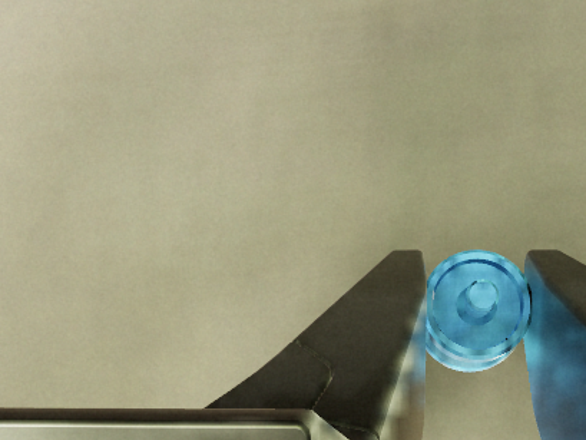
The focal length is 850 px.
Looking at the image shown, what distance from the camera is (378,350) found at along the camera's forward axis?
0.074 meters

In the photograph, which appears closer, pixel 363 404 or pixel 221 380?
pixel 363 404

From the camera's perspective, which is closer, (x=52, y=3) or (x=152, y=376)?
(x=152, y=376)

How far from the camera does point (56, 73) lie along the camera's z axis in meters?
0.183

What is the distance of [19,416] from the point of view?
0.126ft

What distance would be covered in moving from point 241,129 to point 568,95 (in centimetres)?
6.7

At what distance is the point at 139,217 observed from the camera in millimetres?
173

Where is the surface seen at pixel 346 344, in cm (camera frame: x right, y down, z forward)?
(0.5, 1.1, 7.6)

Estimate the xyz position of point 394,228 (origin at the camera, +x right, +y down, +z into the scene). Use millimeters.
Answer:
(20, 2, 167)

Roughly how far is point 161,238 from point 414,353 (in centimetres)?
9.7

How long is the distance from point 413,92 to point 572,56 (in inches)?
1.32

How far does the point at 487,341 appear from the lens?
102 mm

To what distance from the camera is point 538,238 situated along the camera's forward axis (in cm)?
16.3

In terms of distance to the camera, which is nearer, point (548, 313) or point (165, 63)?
point (548, 313)

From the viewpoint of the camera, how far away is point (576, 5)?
0.174m

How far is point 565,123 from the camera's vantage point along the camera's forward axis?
168mm

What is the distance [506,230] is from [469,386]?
1.24 inches
